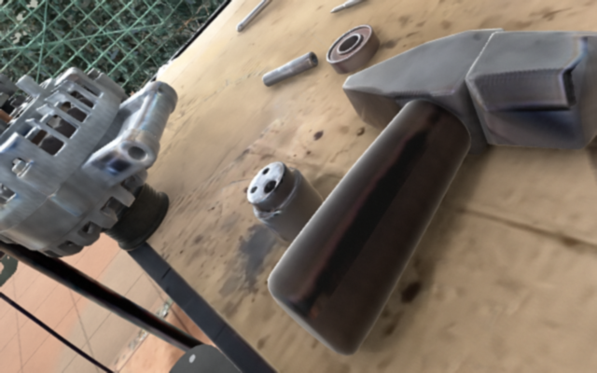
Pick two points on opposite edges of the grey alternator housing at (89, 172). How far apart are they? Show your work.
True size ≈ 12.4 cm
Opposite edges: (89, 72), (89, 245)
Size in the image = 245 − 72 = 173 px
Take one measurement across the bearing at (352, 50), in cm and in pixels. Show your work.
True size ≈ 3.9 cm
Opposite edges: (330, 65), (376, 34)
Size in the image = √((376 − 330)² + (65 − 34)²) = 55 px
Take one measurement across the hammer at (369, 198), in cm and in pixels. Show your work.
True size ≈ 14.5 cm
Opposite edges: (268, 289), (556, 30)
Size in the image = √((556 − 268)² + (289 − 30)²) = 387 px
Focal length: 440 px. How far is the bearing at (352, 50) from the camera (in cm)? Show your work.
Distance from the camera = focal length × true size / size in the image = 440 × 3.9 / 55 = 31.2 cm
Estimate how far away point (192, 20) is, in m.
0.773
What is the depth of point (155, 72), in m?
0.805
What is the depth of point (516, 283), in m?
0.156
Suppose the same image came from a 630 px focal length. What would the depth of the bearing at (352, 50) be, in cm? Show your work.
Distance from the camera = focal length × true size / size in the image = 630 × 3.9 / 55 = 44.7 cm
